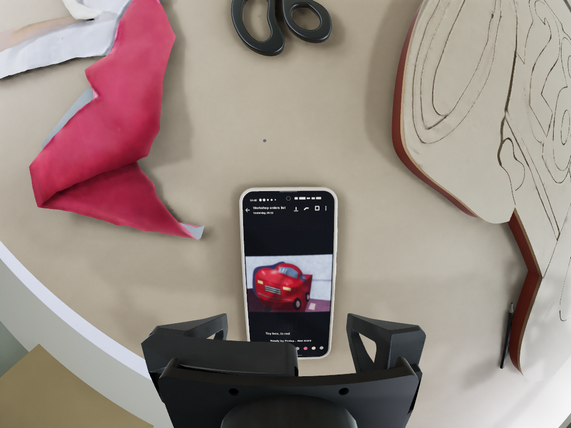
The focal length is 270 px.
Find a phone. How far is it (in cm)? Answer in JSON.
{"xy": [286, 283], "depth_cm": 22.4}
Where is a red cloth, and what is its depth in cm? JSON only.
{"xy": [115, 127], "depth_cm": 18.5}
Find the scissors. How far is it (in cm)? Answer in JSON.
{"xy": [276, 45], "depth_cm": 19.7}
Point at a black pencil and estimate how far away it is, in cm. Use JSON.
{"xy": [504, 357], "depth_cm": 24.2}
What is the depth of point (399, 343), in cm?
11.0
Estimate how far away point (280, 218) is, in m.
0.216
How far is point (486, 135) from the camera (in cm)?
18.5
